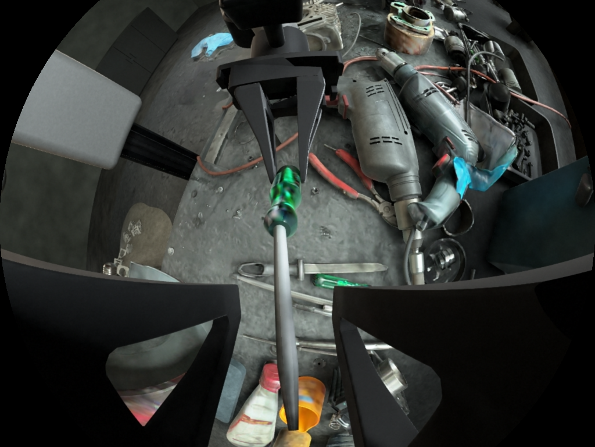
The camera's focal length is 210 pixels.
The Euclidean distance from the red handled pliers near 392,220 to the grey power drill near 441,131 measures 0.15 m.
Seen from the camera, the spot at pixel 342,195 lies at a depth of 0.29 m.
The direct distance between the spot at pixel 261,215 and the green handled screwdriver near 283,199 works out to 0.21 m.
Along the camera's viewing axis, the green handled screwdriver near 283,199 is 0.11 m out.
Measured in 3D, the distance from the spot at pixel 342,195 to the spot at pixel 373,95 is 0.15 m.
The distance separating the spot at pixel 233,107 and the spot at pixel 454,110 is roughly 0.40 m.
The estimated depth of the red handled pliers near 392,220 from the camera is 0.26 m.
